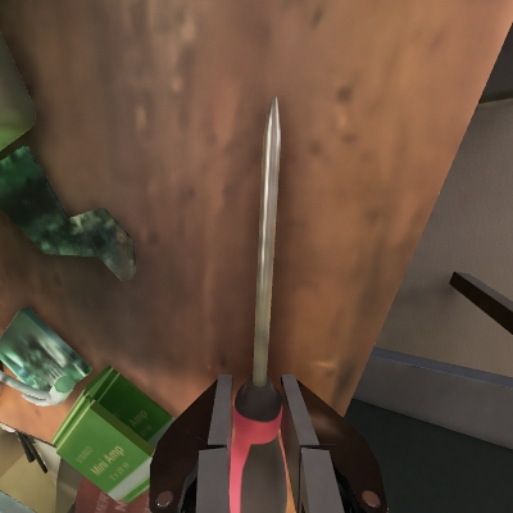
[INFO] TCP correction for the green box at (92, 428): Left: 9.3 cm, down: 3.7 cm
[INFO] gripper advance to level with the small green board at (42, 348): 5.0 cm
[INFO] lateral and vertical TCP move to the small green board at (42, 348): Left: 13.7 cm, up: 0.1 cm
